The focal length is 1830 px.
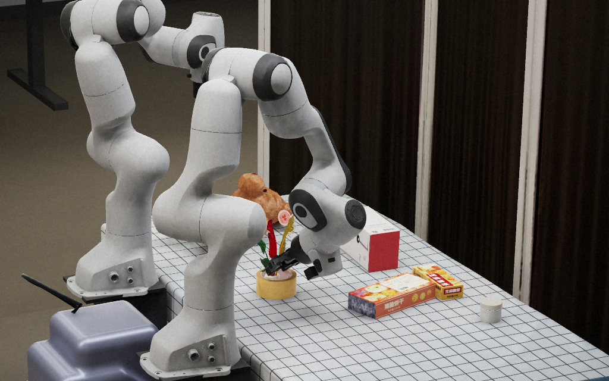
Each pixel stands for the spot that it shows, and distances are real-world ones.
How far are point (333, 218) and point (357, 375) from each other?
385 millimetres

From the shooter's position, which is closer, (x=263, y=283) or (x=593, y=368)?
(x=593, y=368)

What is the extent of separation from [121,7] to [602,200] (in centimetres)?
143.3

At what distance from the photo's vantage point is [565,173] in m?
4.867

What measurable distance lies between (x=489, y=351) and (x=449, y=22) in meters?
1.323

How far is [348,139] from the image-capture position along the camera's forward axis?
5.443 metres

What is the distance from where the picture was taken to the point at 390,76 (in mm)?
5344

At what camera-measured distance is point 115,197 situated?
4.393m

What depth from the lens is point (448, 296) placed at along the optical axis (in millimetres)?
4438

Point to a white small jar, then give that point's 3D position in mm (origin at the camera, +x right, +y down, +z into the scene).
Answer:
[487,318], at (430, 301, 4303)

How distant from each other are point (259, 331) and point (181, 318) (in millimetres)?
271

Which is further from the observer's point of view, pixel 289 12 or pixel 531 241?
pixel 289 12

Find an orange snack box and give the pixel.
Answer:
[372,306]

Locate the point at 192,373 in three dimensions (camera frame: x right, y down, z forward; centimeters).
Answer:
(-24.3, 39.9, 400.0)

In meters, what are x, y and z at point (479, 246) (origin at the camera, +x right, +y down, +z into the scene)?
(0.496, 0.157, 5.191)

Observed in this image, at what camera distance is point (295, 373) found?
4031 millimetres

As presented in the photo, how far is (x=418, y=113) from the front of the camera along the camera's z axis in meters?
5.355

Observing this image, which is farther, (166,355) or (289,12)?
(289,12)

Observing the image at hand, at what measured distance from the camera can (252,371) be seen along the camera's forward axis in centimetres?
412.9
